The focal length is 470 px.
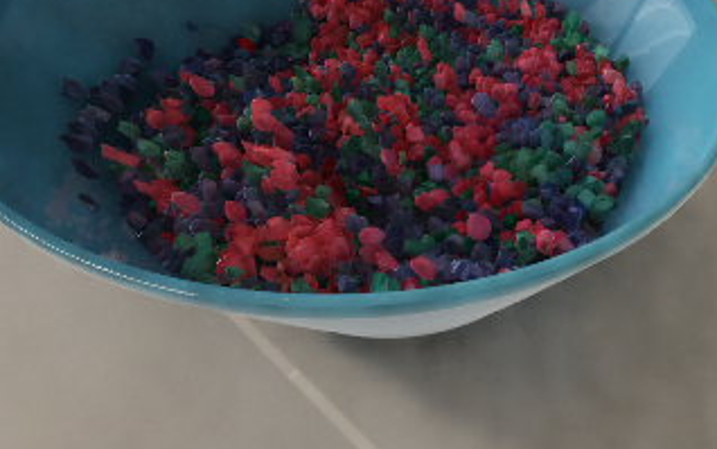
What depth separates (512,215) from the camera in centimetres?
11.4

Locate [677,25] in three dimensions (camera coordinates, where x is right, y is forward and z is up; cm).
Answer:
(9.2, 12.1, 5.7)

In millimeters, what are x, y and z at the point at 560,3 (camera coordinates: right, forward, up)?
(73, 161, 76)

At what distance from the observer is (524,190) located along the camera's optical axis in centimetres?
12.0

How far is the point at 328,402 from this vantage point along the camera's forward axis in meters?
0.128

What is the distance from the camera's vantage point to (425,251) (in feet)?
0.361

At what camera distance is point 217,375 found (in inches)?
5.49

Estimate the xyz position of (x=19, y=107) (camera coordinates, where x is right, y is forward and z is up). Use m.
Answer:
(-0.067, 0.132, 0.023)

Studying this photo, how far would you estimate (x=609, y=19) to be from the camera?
0.483ft

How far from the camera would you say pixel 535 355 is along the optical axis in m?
0.124

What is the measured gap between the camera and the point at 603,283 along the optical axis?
136 mm

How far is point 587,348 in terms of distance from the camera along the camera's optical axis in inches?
4.82

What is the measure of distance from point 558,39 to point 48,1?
0.139 meters
